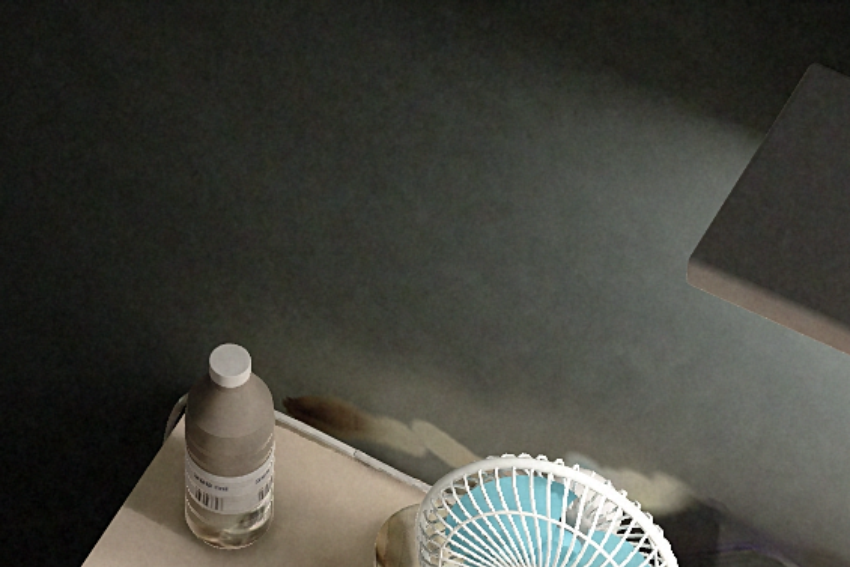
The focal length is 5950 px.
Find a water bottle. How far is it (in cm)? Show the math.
Position in the image: (242, 433)
Edges: (185, 460), (273, 460)
Span in the image = 273 - 185 = 88 px
True span: about 6.4 cm
Distance = focal length * true span / span in the image = 5950 * 6.4 / 88 = 432.7 cm
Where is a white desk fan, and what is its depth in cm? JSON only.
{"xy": [555, 521], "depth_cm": 416.2}
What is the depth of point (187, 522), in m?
4.437
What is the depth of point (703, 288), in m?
3.789
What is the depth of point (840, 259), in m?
3.784
